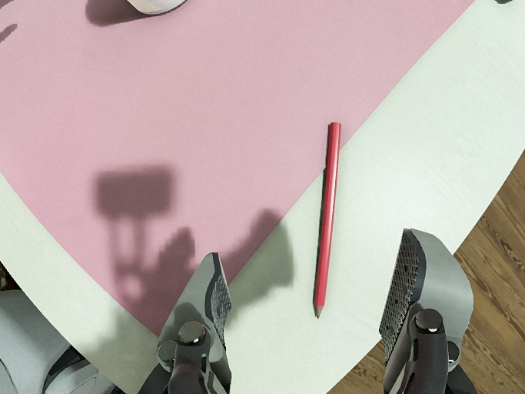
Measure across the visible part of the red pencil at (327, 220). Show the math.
True size ≈ 15.4 cm
Endpoints: (319, 316), (336, 122)
Size in the image = √((336 − 319)² + (316 − 122)²) = 195 px
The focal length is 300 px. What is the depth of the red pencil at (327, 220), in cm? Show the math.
Depth = focal length × true size ÷ size in the image = 300 × 15.4 ÷ 195 = 23.7 cm
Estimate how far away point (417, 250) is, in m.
0.089
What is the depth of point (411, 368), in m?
0.068
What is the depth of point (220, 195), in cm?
23.1
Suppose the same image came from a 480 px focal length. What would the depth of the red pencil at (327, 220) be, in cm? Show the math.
Depth = focal length × true size ÷ size in the image = 480 × 15.4 ÷ 195 = 37.9 cm
